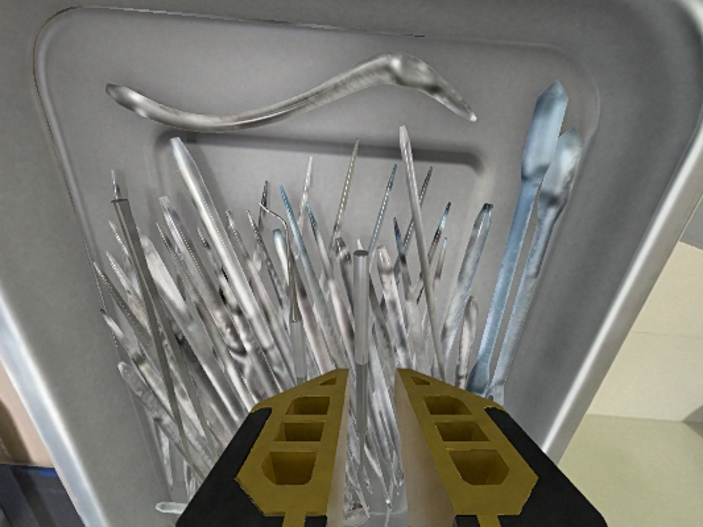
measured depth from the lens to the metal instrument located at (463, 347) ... 135 millimeters
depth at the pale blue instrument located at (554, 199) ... 105 millimeters
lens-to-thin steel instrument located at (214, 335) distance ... 127 millimeters
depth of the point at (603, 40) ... 85 millimeters
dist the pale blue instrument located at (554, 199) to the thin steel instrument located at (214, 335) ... 135 millimeters
